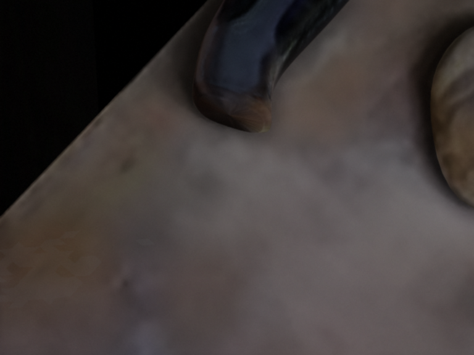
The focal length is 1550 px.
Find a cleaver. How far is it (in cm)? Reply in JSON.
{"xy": [257, 58], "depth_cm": 48.8}
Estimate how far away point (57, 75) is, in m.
0.913
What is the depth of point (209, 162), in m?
0.497
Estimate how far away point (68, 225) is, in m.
0.487
